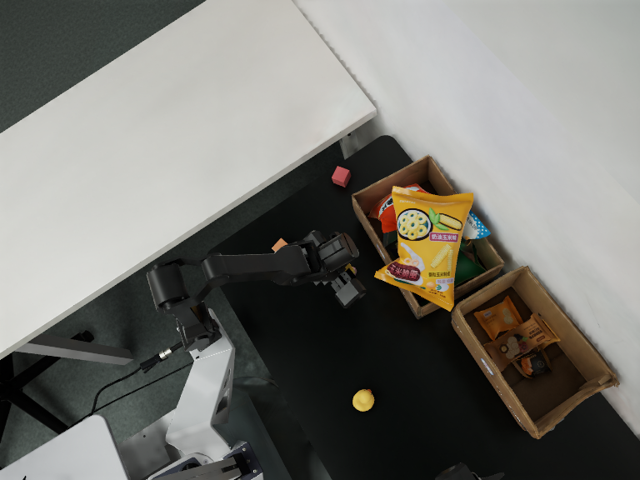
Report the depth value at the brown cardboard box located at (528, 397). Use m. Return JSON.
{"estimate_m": 1.18}

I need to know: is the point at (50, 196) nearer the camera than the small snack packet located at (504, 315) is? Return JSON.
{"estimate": false}

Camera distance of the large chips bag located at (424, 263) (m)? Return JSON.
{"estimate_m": 1.09}

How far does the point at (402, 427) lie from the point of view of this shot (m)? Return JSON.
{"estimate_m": 1.22}

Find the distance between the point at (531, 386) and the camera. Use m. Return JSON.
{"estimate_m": 1.18}

